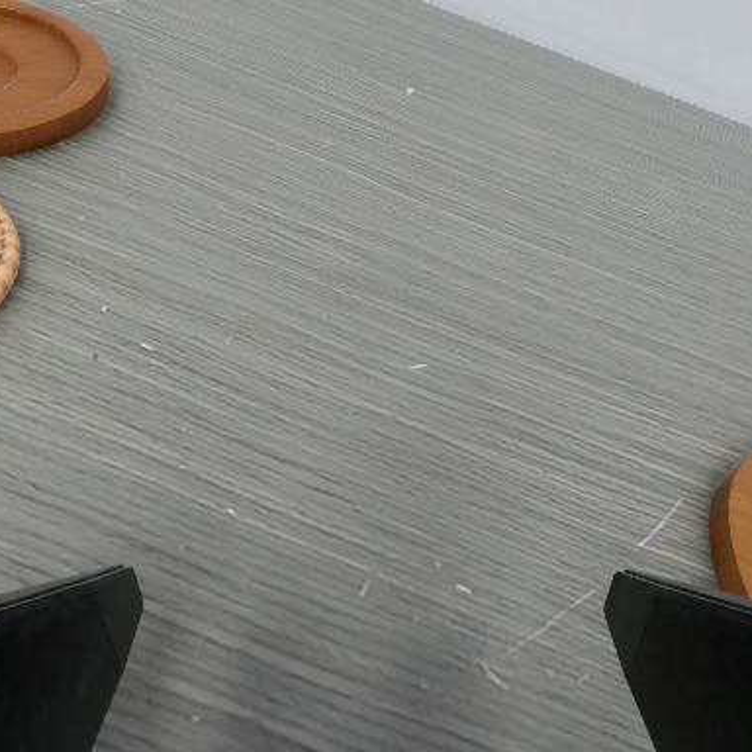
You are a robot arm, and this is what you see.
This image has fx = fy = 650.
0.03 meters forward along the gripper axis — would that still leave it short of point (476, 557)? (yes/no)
Yes.
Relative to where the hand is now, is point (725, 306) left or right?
Right.
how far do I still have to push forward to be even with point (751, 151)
About 0.320 meters.
